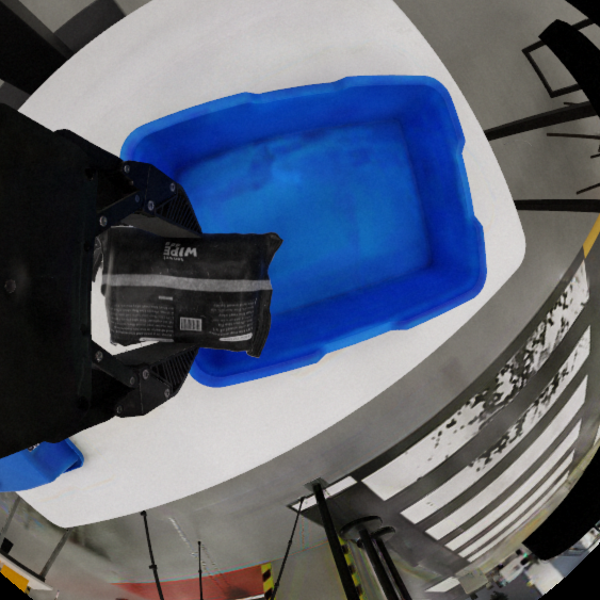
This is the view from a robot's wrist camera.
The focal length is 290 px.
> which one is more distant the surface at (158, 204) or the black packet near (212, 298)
Between the surface at (158, 204) and the black packet near (212, 298), the more distant from the lens is the black packet near (212, 298).
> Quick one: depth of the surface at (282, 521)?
In this image, the depth of the surface at (282, 521) is roughly 151.7 cm.
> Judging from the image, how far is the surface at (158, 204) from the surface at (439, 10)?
As the crow flies, the surface at (158, 204) to the surface at (439, 10) is 182.4 cm.
